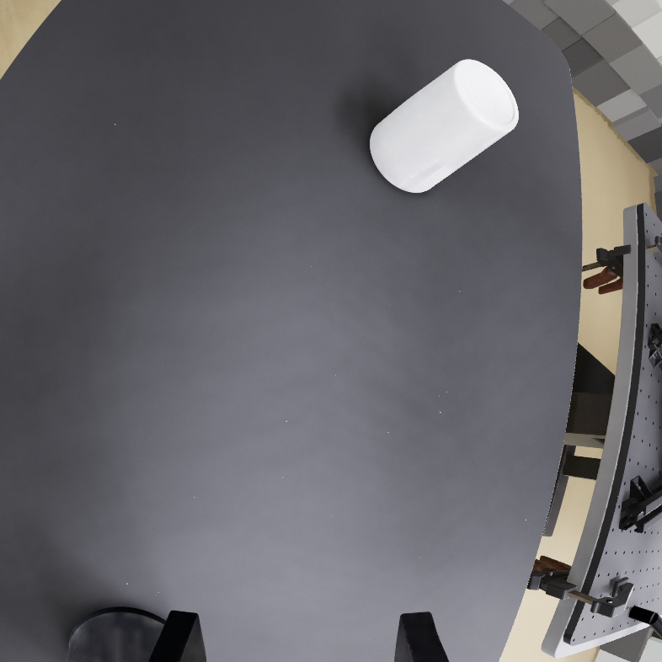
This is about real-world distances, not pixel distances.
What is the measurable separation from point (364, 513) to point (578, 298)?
39.1cm

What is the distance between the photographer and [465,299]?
0.42m

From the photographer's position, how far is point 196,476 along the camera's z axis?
299 millimetres

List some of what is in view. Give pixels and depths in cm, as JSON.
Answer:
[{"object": "white mug", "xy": [457, 97], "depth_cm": 28.4}]

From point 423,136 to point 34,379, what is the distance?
1.168 ft

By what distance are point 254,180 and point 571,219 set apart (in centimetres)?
43.7

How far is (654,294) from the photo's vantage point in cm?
51.2

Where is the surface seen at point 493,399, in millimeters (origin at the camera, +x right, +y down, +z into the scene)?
(169, 71, 424)

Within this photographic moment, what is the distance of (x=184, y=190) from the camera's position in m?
0.32

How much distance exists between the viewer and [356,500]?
350mm

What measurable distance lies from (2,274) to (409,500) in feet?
1.27

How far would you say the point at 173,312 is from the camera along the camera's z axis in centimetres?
30.5

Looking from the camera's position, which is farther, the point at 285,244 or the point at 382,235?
the point at 382,235

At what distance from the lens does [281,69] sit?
0.36 meters

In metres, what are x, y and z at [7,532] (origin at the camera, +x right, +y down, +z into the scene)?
(-0.237, 0.150, 0.232)

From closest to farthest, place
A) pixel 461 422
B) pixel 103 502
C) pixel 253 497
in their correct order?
pixel 103 502
pixel 253 497
pixel 461 422

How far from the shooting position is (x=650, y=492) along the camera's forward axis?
1.426 feet

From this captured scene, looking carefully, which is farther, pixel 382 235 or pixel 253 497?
pixel 382 235
